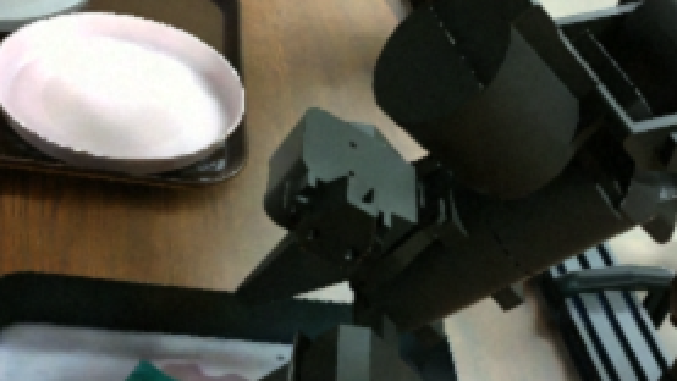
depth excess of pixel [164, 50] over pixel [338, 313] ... 0.225 m
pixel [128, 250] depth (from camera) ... 0.709 m
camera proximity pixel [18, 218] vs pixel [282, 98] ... Pixel [18, 218]
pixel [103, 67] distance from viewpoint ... 0.849 m
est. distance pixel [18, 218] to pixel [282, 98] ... 0.256 m
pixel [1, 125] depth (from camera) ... 0.771 m
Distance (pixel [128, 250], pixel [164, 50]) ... 0.228 m
